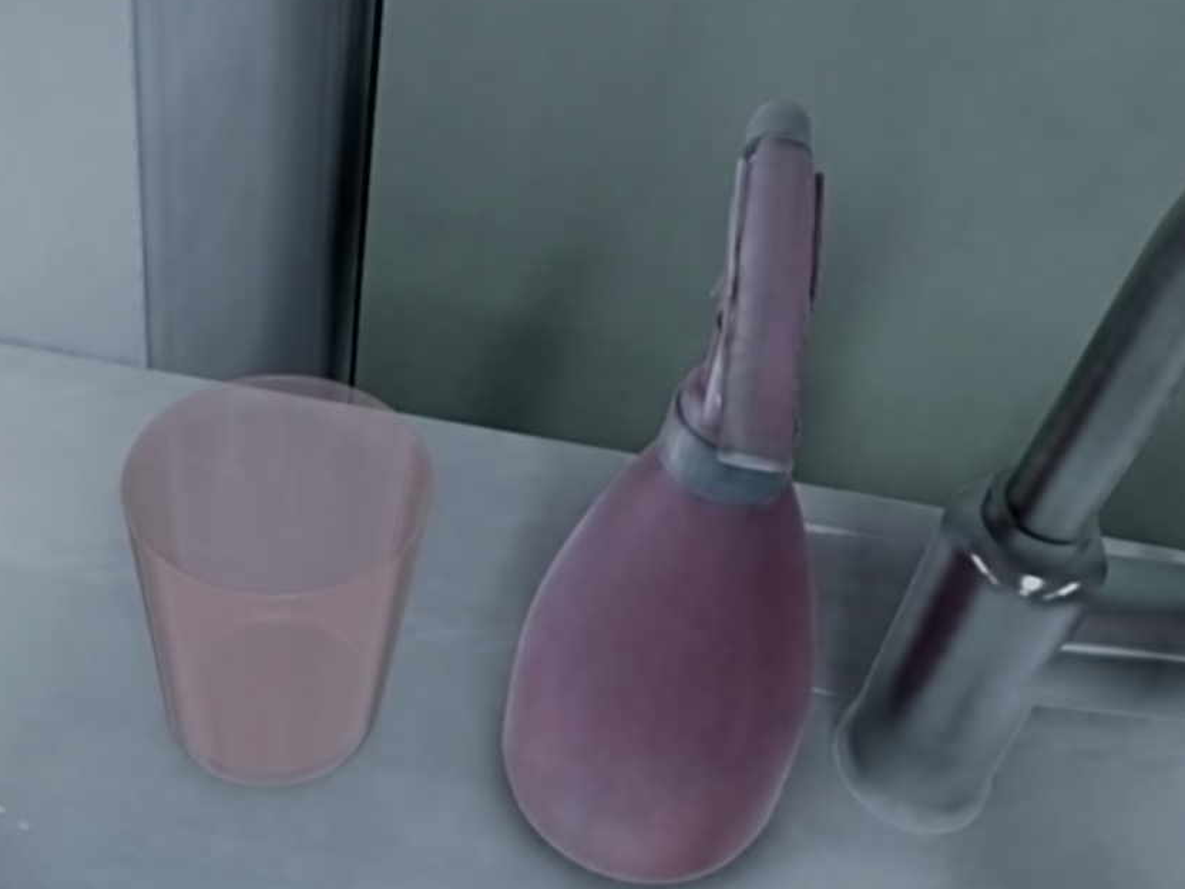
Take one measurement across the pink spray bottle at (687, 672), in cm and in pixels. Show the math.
Physical size ≈ 7.8 cm
Edges: (524, 625), (808, 708)
Size in the image = √((808 − 524)² + (708 − 625)²) = 296 px
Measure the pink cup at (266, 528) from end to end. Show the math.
Physical size ≈ 11.2 cm
Edges: (205, 769), (305, 376)
Size in the image = √((305 − 205)² + (769 − 376)²) = 406 px
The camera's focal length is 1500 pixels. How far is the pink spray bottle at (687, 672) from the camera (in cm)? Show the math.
Distance = focal length × physical size / size in the image = 1500 × 7.8 / 296 = 39.5 cm
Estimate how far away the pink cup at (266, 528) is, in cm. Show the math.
Distance = focal length × physical size / size in the image = 1500 × 11.2 / 406 = 41.4 cm
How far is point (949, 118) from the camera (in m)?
0.521
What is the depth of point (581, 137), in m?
0.549
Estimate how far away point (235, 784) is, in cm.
42.6
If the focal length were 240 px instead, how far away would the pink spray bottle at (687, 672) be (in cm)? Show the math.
Distance = focal length × physical size / size in the image = 240 × 7.8 / 296 = 6.3 cm
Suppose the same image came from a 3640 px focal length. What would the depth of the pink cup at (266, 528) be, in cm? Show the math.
Distance = focal length × physical size / size in the image = 3640 × 11.2 / 406 = 100.4 cm
